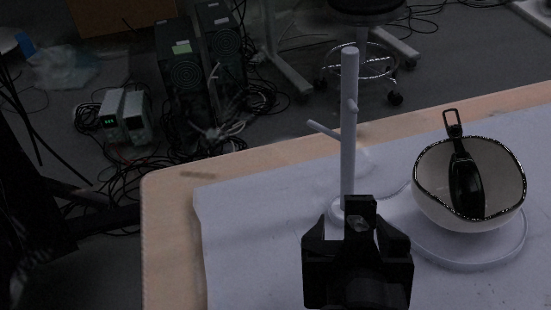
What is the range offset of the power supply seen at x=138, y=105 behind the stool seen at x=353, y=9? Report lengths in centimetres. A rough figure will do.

The power supply seen at x=138, y=105 is 28 cm farther back.

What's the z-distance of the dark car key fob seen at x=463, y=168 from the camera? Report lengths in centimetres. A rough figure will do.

The camera is 57 cm from the dark car key fob seen at x=463, y=168.

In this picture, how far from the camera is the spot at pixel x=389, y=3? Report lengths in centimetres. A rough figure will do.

Depth: 169 cm.

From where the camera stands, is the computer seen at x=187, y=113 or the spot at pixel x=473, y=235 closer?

The spot at pixel x=473, y=235 is nearer.

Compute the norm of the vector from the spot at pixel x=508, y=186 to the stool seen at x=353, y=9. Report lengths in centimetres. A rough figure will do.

Roughly 126 cm in a straight line.

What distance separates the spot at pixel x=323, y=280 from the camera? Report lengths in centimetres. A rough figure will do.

Maybe 41 cm.

